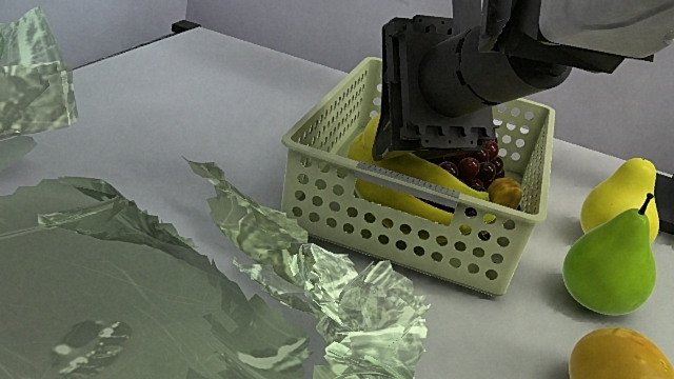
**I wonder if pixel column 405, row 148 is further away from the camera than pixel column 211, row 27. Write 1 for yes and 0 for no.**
0

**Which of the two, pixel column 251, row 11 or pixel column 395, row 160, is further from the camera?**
pixel column 251, row 11

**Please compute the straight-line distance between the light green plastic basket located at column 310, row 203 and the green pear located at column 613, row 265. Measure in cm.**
24 centimeters

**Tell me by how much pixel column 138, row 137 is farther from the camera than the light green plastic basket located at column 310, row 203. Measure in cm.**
13 centimeters

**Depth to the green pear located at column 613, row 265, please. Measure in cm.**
59 centimeters

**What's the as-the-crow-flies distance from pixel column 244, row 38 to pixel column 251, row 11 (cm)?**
4 centimeters

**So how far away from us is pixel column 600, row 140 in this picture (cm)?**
102 centimeters

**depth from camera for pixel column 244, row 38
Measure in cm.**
114 centimeters

